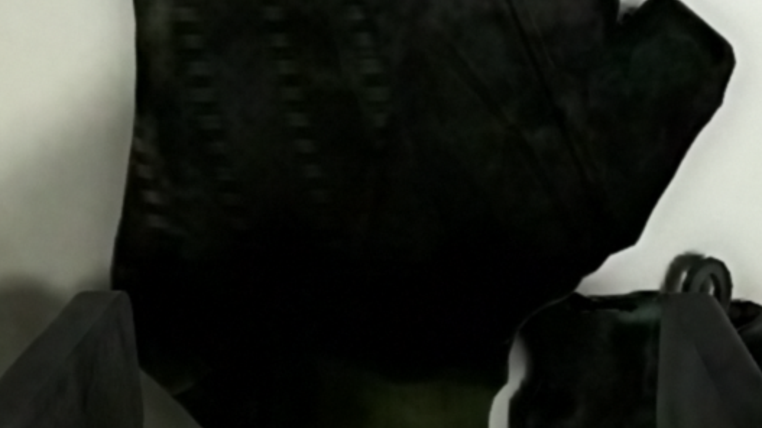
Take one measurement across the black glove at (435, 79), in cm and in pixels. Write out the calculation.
True span ~ 12.2 cm
Opposite edges: (134, 112), (733, 48)
Apparent span = sqrt((733 - 134)**2 + (112 - 48)**2) = 602 px
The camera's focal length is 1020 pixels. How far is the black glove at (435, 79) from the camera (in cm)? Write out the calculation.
Distance = focal length * true span / apparent span = 1020 * 12.2 / 602 = 20.7 cm
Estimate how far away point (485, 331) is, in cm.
22.3
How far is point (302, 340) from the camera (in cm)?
22.4
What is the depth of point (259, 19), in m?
0.208
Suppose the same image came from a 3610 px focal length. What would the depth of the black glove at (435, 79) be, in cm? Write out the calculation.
Distance = focal length * true span / apparent span = 3610 * 12.2 / 602 = 73.2 cm
